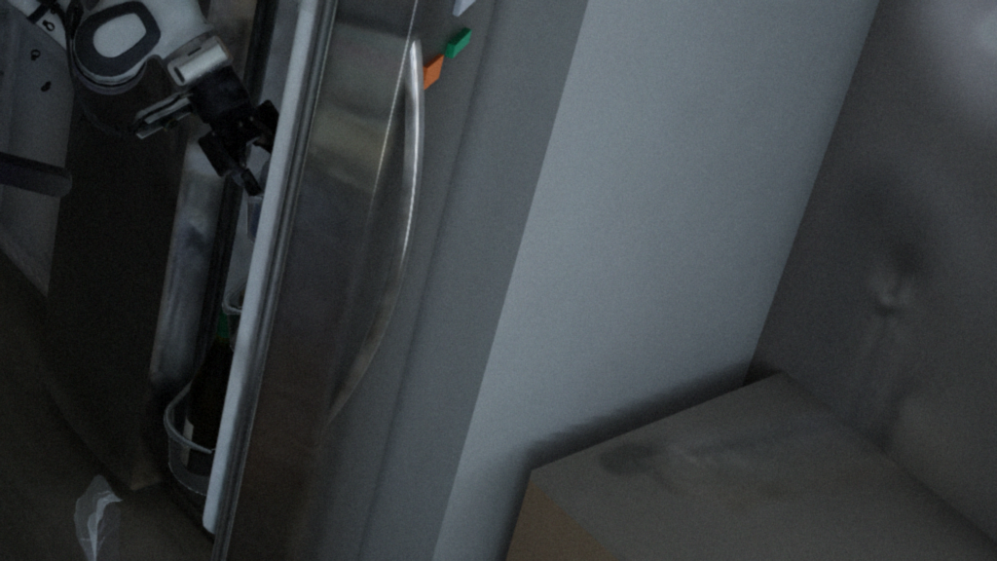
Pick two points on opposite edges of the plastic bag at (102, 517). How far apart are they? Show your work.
Physical size ≈ 6.0 cm
Endpoints: (74, 516), (120, 519)
Size in pixels = sqrt((120 - 74)^2 + (519 - 516)^2) = 46 px
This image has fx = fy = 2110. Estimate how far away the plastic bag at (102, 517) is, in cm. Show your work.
Distance = focal length * physical size / size in pixels = 2110 * 6.0 / 46 = 275.2 cm
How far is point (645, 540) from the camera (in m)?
3.183
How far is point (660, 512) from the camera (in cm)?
324.6
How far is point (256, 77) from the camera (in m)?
3.566
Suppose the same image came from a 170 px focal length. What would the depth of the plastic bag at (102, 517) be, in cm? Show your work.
Distance = focal length * physical size / size in pixels = 170 * 6.0 / 46 = 22.2 cm
